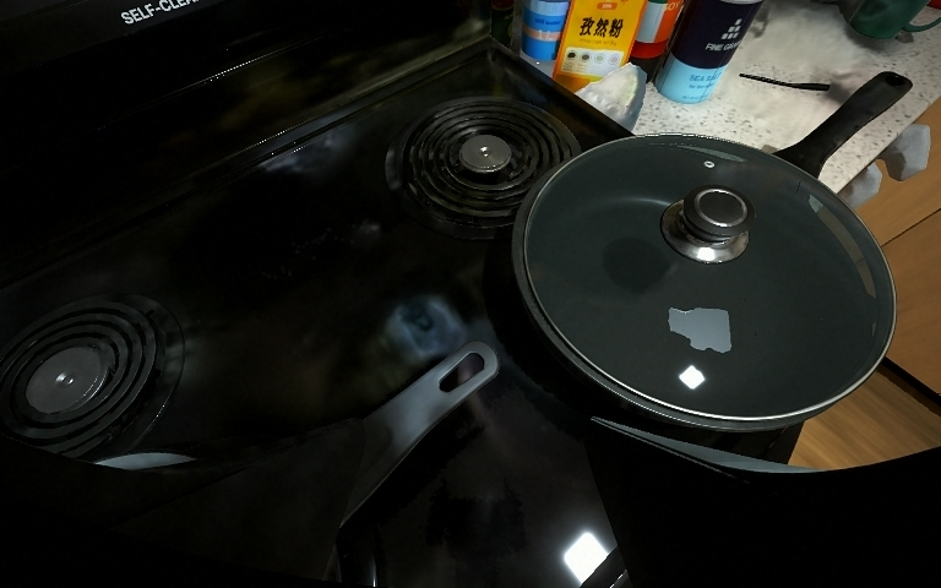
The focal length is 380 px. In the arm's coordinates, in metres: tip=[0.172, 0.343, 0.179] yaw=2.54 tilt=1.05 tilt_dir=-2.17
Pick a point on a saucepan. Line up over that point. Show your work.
Saucepan: at (380, 450)
Where the gripper would land: (476, 470)
Error right in the picture ≈ -0.053 m
Error up in the picture ≈ 0.005 m
Picture right, in the arm's axes = (cos(yaw), sin(yaw)) = (cos(2.54), sin(2.54)) = (-0.824, 0.566)
Picture up, in the arm's axes = (-sin(yaw), cos(yaw)) = (-0.566, -0.824)
Move = error right · picture right + error up · picture up = -0.053 · (-0.824, 0.566) + 0.005 · (-0.566, -0.824) = (0.041, -0.034) m
Target = tip + move = (0.172, 0.343) + (0.041, -0.034) = (0.213, 0.309) m
Length of the move = √(0.041² + (-0.034)²) = 0.053 m
Lined up to begin with (within 0.02 m)? 0.053 ≥ 0.02, so no
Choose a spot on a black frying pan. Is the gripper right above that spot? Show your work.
Black frying pan: at (536, 317)
Where the gripper would land: (476, 470)
Error right in the picture ≈ 0.043 m
Error up in the picture ≈ 0.094 m
Picture right, in the arm's axes = (cos(yaw), sin(yaw)) = (cos(2.54), sin(2.54)) = (-0.824, 0.566)
Picture up, in the arm's axes = (-sin(yaw), cos(yaw)) = (-0.566, -0.824)
Move = error right · picture right + error up · picture up = 0.043 · (-0.824, 0.566) + 0.094 · (-0.566, -0.824) = (-0.089, -0.053) m
Target = tip + move = (0.172, 0.343) + (-0.089, -0.053) = (0.083, 0.290) m
Length of the move = √((-0.089)² + (-0.053)²) = 0.104 m
Lined up (within 0.02 m)? 0.104 ≥ 0.02, so no
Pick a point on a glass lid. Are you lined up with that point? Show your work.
Glass lid: at (741, 229)
Where the gripper would land: (476, 470)
Error right in the picture ≈ 0.176 m
Error up in the picture ≈ 0.137 m
Picture right, in the arm's axes = (cos(yaw), sin(yaw)) = (cos(2.54), sin(2.54)) = (-0.824, 0.566)
Picture up, in the arm's axes = (-sin(yaw), cos(yaw)) = (-0.566, -0.824)
Move = error right · picture right + error up · picture up = 0.176 · (-0.824, 0.566) + 0.137 · (-0.566, -0.824) = (-0.223, -0.013) m
Target = tip + move = (0.172, 0.343) + (-0.223, -0.013) = (-0.051, 0.330) m
Length of the move = √((-0.223)² + (-0.013)²) = 0.223 m
Lined up (within 0.02 m)? 0.223 ≥ 0.02, so no
